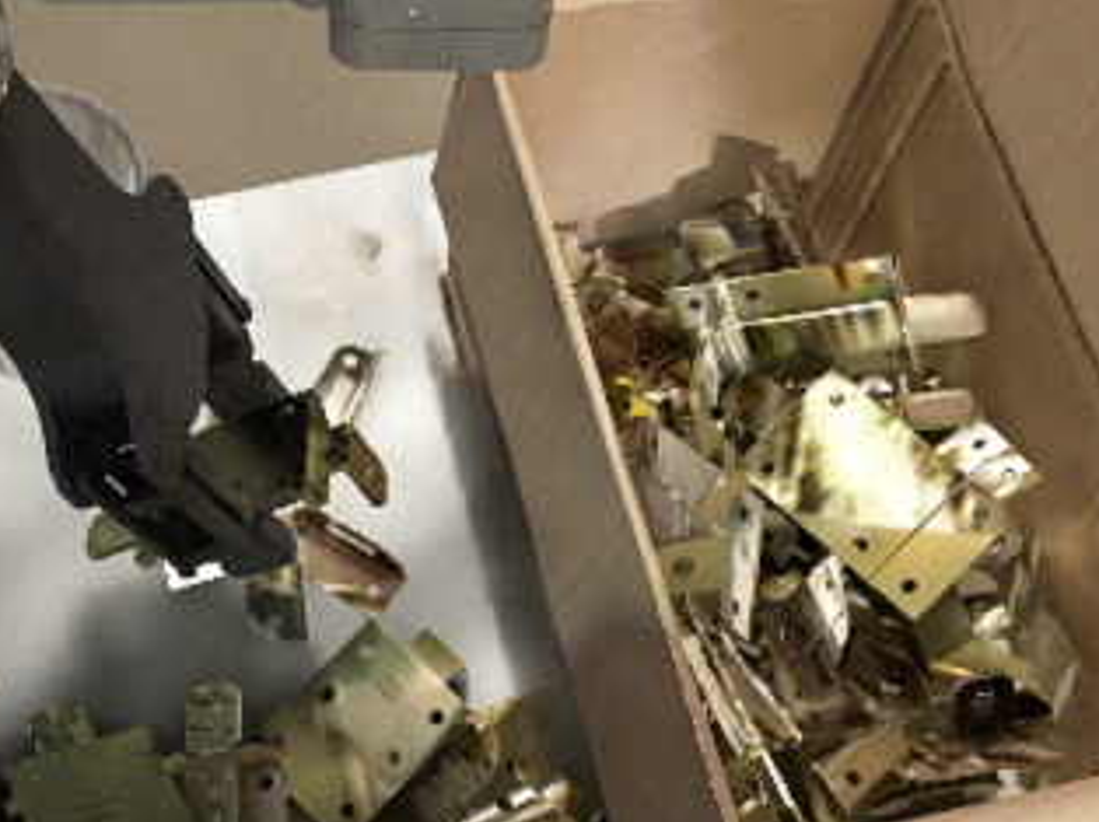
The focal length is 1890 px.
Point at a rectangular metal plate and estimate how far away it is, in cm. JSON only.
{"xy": [841, 463], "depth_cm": 51.9}
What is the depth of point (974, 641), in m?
0.516
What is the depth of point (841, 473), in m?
0.518
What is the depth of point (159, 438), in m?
0.421
